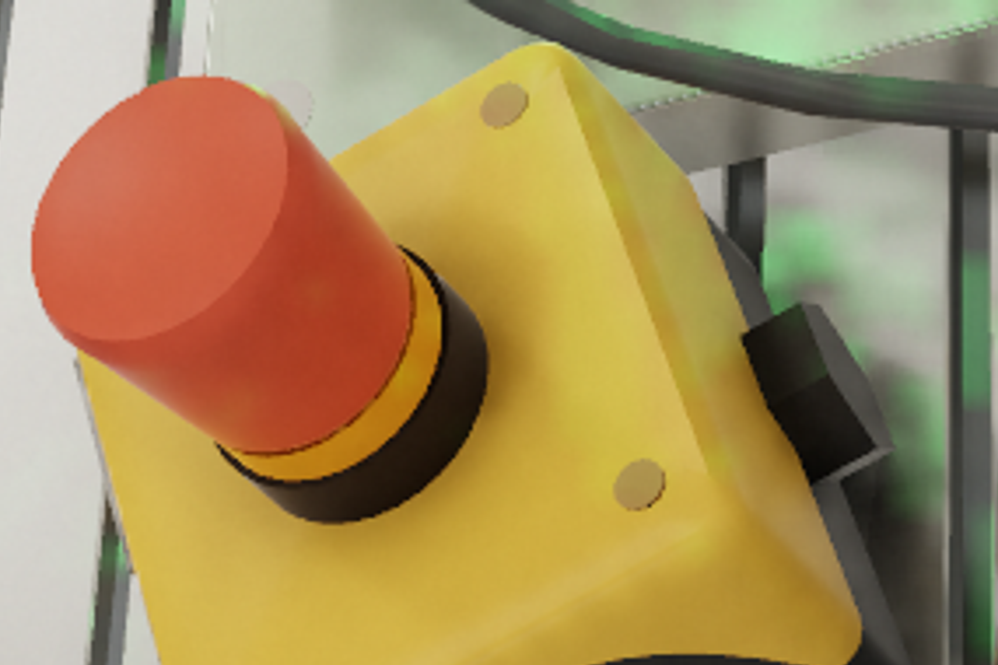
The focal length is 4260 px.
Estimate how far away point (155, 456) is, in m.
0.485
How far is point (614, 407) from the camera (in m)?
0.455
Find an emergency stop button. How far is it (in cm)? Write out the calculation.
Location: (397, 642)
Edge pixels: (137, 577), (850, 355)
Size in the image = sqrt((850 - 137)**2 + (577 - 355)**2) = 747 px
Real size ~ 8.5 cm
Depth = focal length * real size / size in the image = 4260 * 8.5 / 747 = 48.5 cm
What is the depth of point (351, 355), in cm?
44.5
